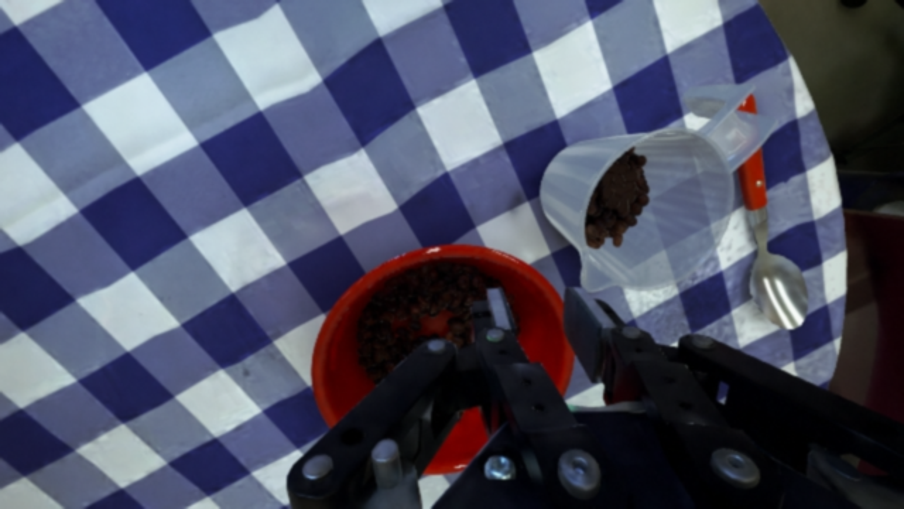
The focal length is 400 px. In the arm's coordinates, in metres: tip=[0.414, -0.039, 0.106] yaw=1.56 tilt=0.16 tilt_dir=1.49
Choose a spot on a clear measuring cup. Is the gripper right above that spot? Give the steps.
Clear measuring cup: pixel (671, 217)
Where the gripper would land: (494, 259)
Gap right in the picture ~ 0.111 m
Gap up in the picture ~ 0.017 m
Picture right, in the arm's axes = (cos(yaw), sin(yaw)) = (cos(1.56), sin(1.56)) = (0.011, 1.000)
Picture up, in the arm's axes = (-sin(yaw), cos(yaw)) = (-1.000, 0.011)
Move = gap right * picture right + gap up * picture up = 0.111 * (0.011, 1.000) + 0.017 * (-1.000, 0.011) = (-0.016, 0.111) m
Target = tip + move = (0.414, -0.039) + (-0.016, 0.111) = (0.398, 0.072) m
Distance to move = sqrt((-0.016)**2 + 0.111**2) = 0.112 m
Lined up (within 0.02 m)? 0.112 >= 0.02, so no
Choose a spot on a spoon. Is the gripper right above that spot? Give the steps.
Spoon: pixel (766, 284)
Where the gripper would land: (494, 259)
Gap right in the picture ~ 0.245 m
Gap up in the picture ~ -0.058 m
Picture right, in the arm's axes = (cos(yaw), sin(yaw)) = (cos(1.56), sin(1.56)) = (0.011, 1.000)
Picture up, in the arm's axes = (-sin(yaw), cos(yaw)) = (-1.000, 0.011)
Move = gap right * picture right + gap up * picture up = 0.245 * (0.011, 1.000) + (-0.058) * (-1.000, 0.011) = (0.061, 0.244) m
Target = tip + move = (0.414, -0.039) + (0.061, 0.244) = (0.475, 0.205) m
Distance to move = sqrt(0.061**2 + 0.244**2) = 0.252 m
Lined up (within 0.02 m)? 0.252 >= 0.02, so no
